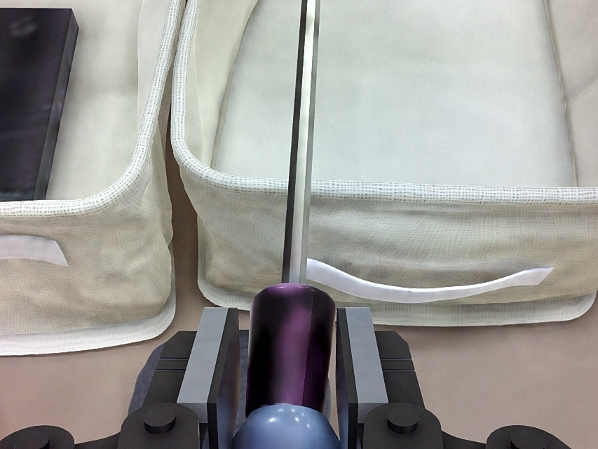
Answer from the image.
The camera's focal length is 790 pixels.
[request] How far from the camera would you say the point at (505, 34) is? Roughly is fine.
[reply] 0.53 m
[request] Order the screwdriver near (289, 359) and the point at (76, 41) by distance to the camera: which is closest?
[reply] the screwdriver near (289, 359)
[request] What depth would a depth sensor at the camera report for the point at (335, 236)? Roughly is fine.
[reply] 0.34 m
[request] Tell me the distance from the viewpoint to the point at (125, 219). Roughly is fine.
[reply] 0.34 m
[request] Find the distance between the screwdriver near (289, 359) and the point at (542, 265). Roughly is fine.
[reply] 0.23 m
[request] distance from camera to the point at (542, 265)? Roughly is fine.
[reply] 0.36 m
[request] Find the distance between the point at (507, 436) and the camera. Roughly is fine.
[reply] 0.12 m
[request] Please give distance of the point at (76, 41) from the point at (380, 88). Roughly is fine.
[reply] 0.21 m
